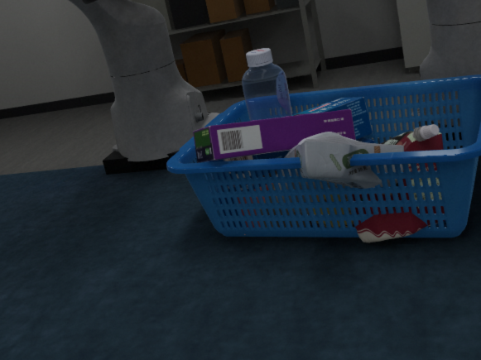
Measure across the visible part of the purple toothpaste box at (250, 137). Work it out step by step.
Actual span ≈ 18.5 cm
Edges: (194, 145), (353, 123)
Span in pixels = √((353 - 194)² + (145 - 123)²) = 161 px
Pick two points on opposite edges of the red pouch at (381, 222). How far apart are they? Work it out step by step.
Actual span ≈ 6.4 cm
Edges: (356, 227), (416, 216)
Span in pixels = √((416 - 356)² + (227 - 216)²) = 61 px
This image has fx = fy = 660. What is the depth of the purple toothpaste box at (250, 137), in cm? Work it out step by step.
Depth = focal length × actual span / span in pixels = 660 × 18.5 / 161 = 75.8 cm
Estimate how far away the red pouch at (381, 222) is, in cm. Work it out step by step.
Depth = focal length × actual span / span in pixels = 660 × 6.4 / 61 = 69.2 cm
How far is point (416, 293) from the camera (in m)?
0.594
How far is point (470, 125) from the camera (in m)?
0.815
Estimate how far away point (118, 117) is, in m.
1.102
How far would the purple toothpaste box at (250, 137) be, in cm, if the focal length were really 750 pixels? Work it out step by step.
Depth = focal length × actual span / span in pixels = 750 × 18.5 / 161 = 86.2 cm
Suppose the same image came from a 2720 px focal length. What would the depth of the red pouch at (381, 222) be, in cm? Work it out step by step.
Depth = focal length × actual span / span in pixels = 2720 × 6.4 / 61 = 285.4 cm
